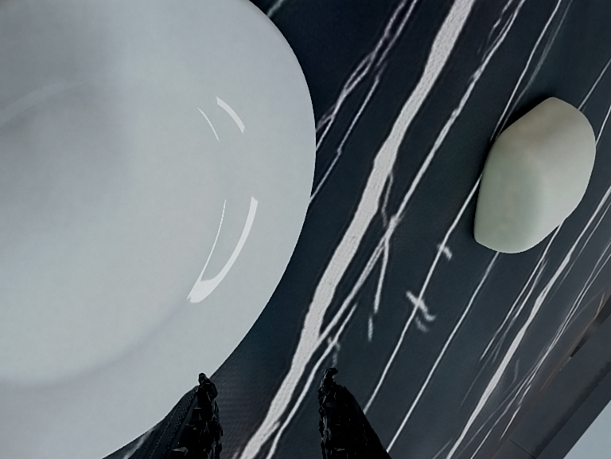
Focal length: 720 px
Let me know the depth of the spot at pixel (x=463, y=427). I need it in cm.
Roughly 59.3 cm.

Checking: how far is the spot at pixel (x=116, y=317) from my camera right now? I need it in cm.
Roughly 22.2 cm.

Guess how far the spot at pixel (x=143, y=29) is from the lens. I need it in cm.
Roughly 16.9 cm.

Would you say the spot at pixel (x=301, y=411) or the spot at pixel (x=277, y=7) is farther from the camera?
The spot at pixel (x=301, y=411).

Next, the distance between the spot at pixel (x=463, y=427) and the spot at pixel (x=143, y=29). I need it in cm.
Roughly 50.2 cm.

Compute the depth of the spot at pixel (x=262, y=200) in camera coordinates. I need it in cm.
Roughly 23.6 cm.

